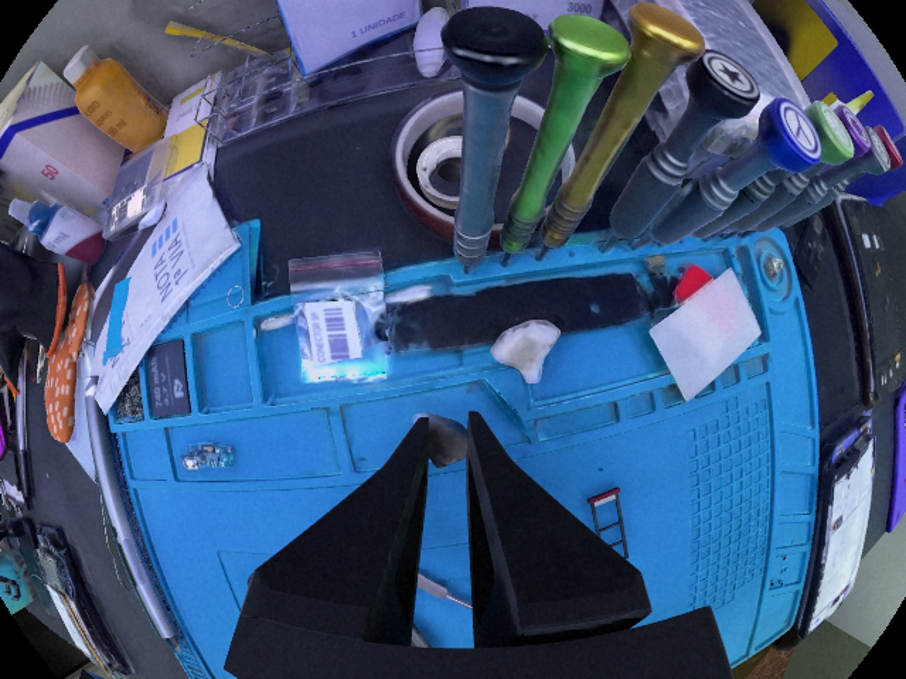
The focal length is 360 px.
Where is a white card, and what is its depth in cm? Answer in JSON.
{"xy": [722, 303], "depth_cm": 14.0}
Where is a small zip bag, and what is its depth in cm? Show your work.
Pixel: (323, 320)
Edge pixels: (334, 254), (345, 358)
Size in the image = √((345 − 334)² + (358 − 254)²) = 105 px
Real size ≈ 4.5 cm
Distance from the camera = focal length × real size ÷ size in the image = 360 × 4.5 ÷ 105 = 15.4 cm
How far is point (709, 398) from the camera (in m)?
0.144
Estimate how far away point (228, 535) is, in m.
0.145
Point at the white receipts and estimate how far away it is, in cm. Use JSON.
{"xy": [180, 251], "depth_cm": 15.6}
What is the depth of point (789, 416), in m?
0.144
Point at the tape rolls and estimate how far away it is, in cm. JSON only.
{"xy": [435, 218], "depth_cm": 14.6}
